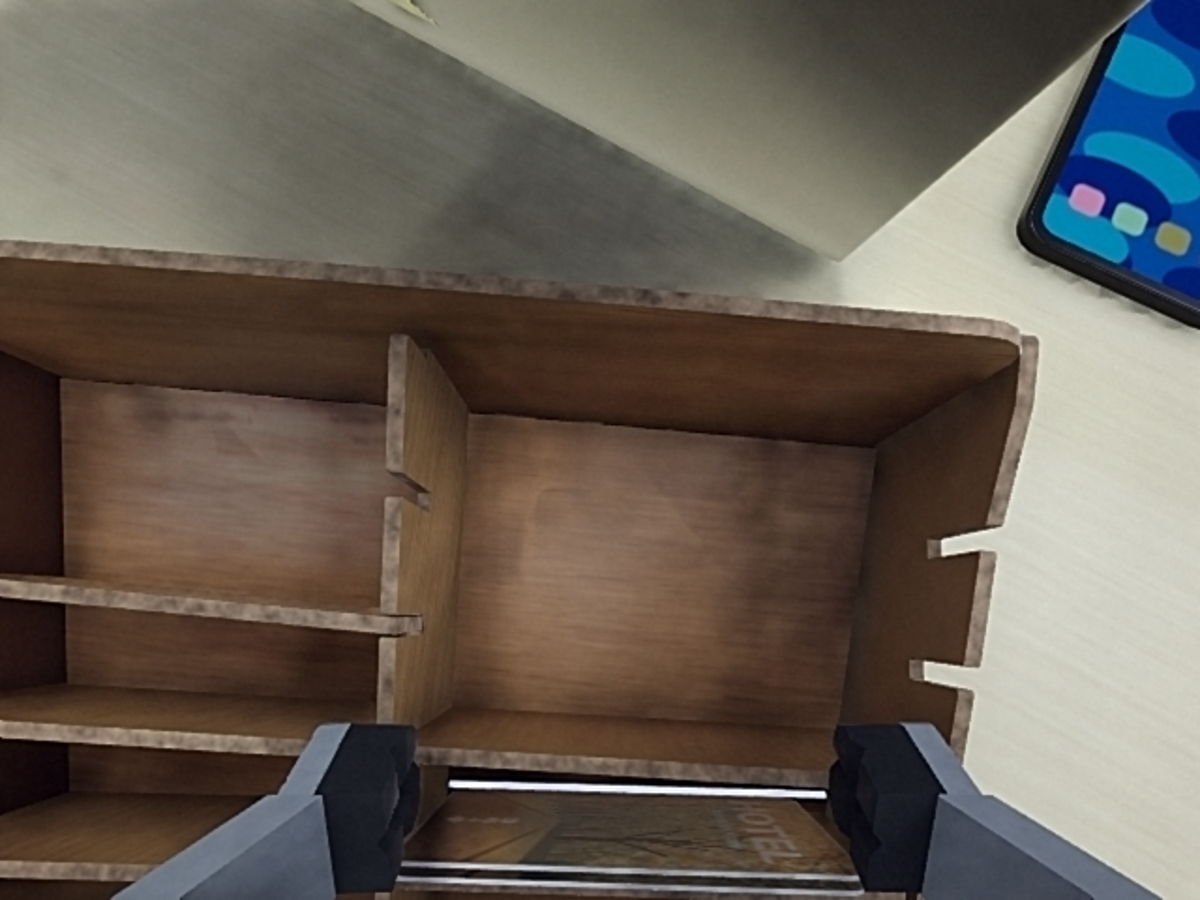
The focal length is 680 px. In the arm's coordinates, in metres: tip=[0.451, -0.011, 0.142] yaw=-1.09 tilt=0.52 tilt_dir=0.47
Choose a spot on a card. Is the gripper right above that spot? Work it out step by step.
Card: at (569, 822)
Where the gripper would land: (616, 705)
Error right in the picture ≈ -0.010 m
Error up in the picture ≈ -0.022 m
Picture right, in the arm's axes = (cos(yaw), sin(yaw)) = (cos(-1.09), sin(-1.09)) = (0.462, -0.887)
Picture up, in the arm's axes = (-sin(yaw), cos(yaw)) = (0.887, 0.462)
Move = error right · picture right + error up · picture up = -0.010 · (0.462, -0.887) + (-0.022) · (0.887, 0.462) = (-0.024, -0.001) m
New position = tip + move = (0.451, -0.011) + (-0.024, -0.001) = (0.427, -0.012) m
Length of the move = √((-0.024)² + (-0.001)²) = 0.024 m
Lined up (within 0.02 m)? 0.024 ≥ 0.02, so no
